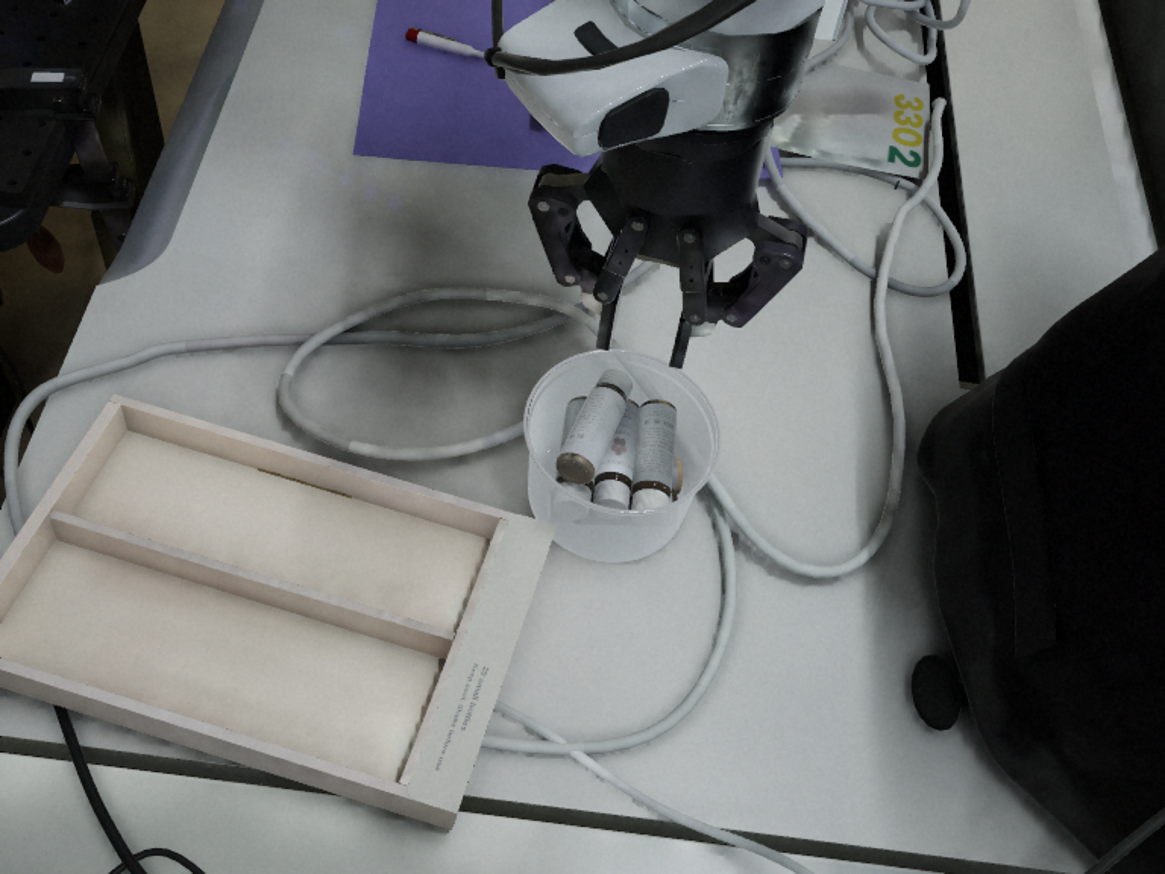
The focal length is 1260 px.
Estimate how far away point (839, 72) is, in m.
1.056
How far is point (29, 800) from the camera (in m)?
0.646
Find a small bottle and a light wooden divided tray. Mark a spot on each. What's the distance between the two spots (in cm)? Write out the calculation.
Small bottle: pixel (586, 445), depth: about 72.3 cm
Light wooden divided tray: pixel (376, 574), depth: about 73.6 cm
Gap in the image plane: about 14.4 cm
Depth gap = 73.6 - 72.3 = 1.3 cm
Straight-line distance = sqrt(gap in the image plane^2 + depth gap^2) = sqrt(14.4^2 + 1.3^2) = 14.5 cm
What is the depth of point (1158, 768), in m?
0.619
